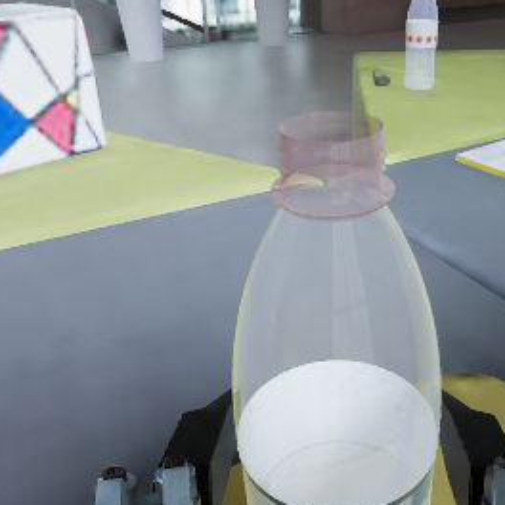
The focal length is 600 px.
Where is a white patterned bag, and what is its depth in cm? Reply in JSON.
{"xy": [35, 109], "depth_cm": 86.6}
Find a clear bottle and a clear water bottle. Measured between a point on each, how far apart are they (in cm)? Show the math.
Clear bottle: at (419, 71), depth ≈ 127.1 cm
Clear water bottle: at (343, 299), depth ≈ 14.7 cm
Gap in the image plane ≈ 42.9 cm
Depth gap = 127.1 - 14.7 = 112.4 cm
Total distance = √(gap in the image plane² + depth gap²) = √(42.9² + 112.4²) = 120.3 cm
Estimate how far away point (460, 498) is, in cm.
15.9
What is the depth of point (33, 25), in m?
0.831
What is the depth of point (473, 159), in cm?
87.5
